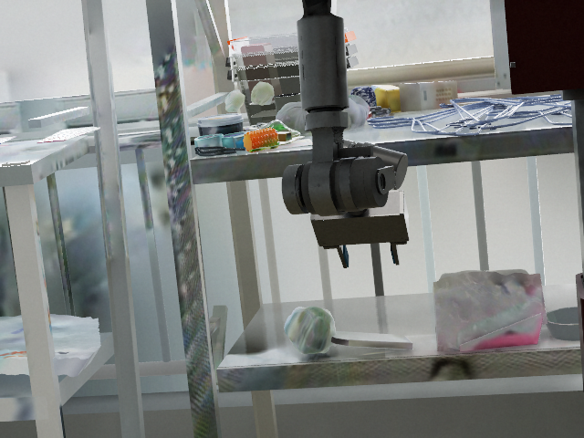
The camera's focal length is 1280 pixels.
[INFO] the white carton at (416, 92) to the grey-white pink bag at (466, 307) straight line: 0.57 m.
[INFO] the flat white slab at (360, 339) depth estimate: 2.52 m.
[INFO] camera-to-white carton at (416, 92) distance: 2.84 m.
[INFO] distance from point (537, 113) to the flat white slab at (360, 339): 0.57 m.
[INFO] depth at the grey-white pink bag at (466, 307): 2.49 m.
[INFO] point (507, 283) z distance from camera: 2.50 m.
[INFO] 3D dist point (507, 283) to point (253, 91): 0.69 m.
[INFO] point (253, 91) camera depth: 2.75 m.
